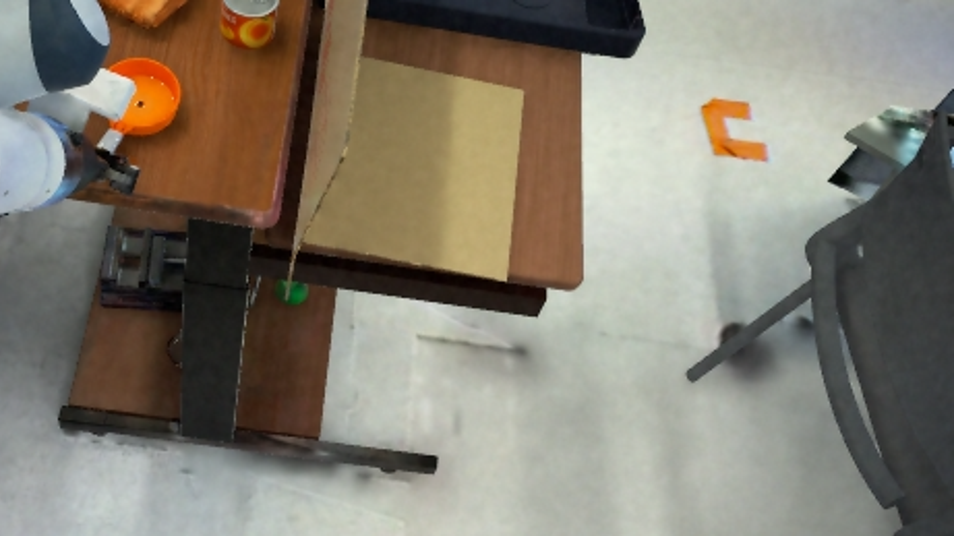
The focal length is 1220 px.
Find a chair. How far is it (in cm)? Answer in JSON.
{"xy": [909, 354], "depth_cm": 157.1}
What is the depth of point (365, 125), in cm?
157.6
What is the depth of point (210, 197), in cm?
133.1
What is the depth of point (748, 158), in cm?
251.8
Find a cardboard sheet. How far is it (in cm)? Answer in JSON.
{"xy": [433, 147], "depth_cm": 157.7}
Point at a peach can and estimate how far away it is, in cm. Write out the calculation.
Location: (239, 38)
Edges: (221, 23), (274, 31)
Size in the image = sqrt((274 - 221)^2 + (31 - 23)^2) = 54 px
True size ≈ 6.2 cm
Distance = focal length * true size / size in the image = 1220 * 6.2 / 54 = 140.1 cm
